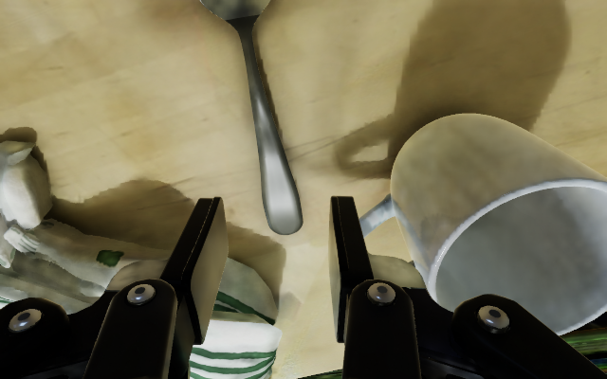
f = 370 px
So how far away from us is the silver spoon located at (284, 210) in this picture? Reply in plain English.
Its depth is about 23.7 cm.
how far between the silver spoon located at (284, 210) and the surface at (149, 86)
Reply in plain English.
~10.6 cm
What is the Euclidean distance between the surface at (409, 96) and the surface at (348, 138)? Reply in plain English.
Roughly 4.1 cm in a straight line.
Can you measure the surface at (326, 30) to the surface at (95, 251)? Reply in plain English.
Looks like 17.7 cm.
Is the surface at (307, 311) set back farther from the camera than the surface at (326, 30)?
yes
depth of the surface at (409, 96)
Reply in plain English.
20.9 cm.
